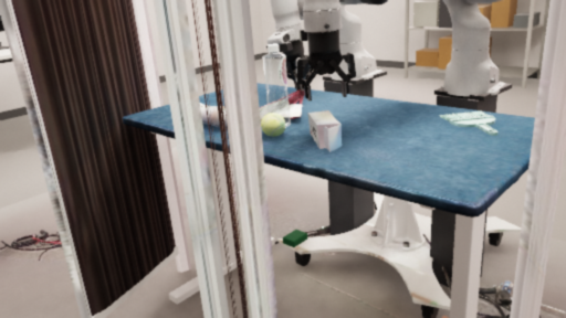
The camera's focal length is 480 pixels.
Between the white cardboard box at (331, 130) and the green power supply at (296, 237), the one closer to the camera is the white cardboard box.
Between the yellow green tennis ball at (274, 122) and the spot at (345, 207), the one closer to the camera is the yellow green tennis ball at (274, 122).
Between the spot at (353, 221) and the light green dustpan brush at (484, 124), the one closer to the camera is the light green dustpan brush at (484, 124).
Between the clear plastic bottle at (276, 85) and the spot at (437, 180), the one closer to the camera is the spot at (437, 180).
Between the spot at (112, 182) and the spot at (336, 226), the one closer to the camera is the spot at (112, 182).
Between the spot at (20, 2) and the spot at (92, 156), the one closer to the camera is the spot at (20, 2).
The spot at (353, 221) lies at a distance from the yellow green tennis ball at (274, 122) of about 0.93 metres.
